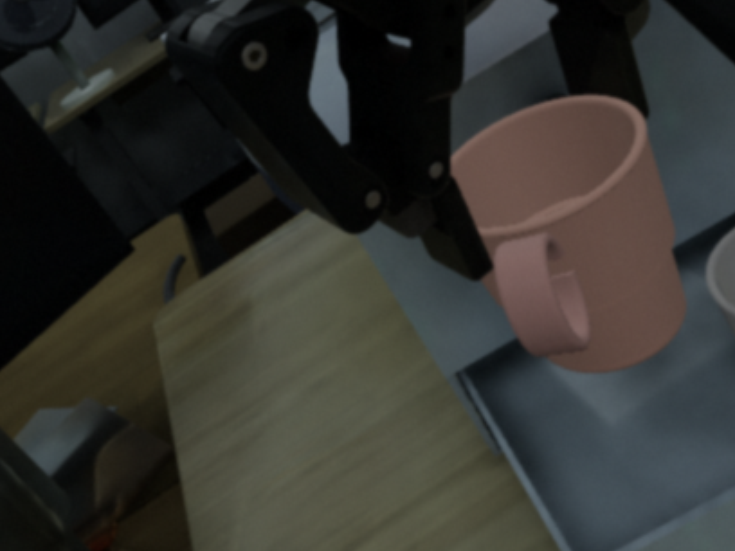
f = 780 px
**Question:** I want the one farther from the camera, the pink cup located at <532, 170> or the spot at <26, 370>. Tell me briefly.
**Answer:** Farther: the spot at <26, 370>

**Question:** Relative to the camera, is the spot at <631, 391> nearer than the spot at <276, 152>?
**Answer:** no

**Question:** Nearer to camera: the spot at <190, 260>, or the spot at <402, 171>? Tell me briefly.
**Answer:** The spot at <402, 171> is the nearer one.

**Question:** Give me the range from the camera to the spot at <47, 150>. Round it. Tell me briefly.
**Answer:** Maybe 81 cm.

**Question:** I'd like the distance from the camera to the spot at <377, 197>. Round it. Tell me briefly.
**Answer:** Its depth is about 18 cm.

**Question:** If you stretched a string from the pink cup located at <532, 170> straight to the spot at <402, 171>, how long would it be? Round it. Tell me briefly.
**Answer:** Roughly 8 cm in a straight line.

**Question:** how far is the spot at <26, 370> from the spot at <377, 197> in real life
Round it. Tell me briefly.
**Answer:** That's roughly 106 cm.

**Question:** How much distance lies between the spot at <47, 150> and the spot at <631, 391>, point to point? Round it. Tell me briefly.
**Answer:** My estimate is 68 cm.

